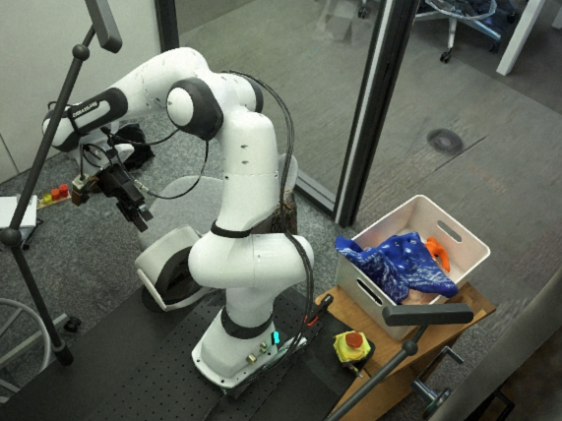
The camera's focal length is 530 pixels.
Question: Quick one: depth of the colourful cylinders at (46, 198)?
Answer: 2.60 m

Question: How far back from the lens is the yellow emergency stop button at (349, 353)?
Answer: 1.32 m

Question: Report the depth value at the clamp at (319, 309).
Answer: 1.43 m

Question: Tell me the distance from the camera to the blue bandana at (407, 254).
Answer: 1.52 m

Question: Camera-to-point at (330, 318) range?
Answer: 1.45 m

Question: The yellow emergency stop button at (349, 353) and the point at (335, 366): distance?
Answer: 0.08 m

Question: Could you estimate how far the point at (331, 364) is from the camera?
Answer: 1.37 m

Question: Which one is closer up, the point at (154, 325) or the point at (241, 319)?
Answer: the point at (241, 319)

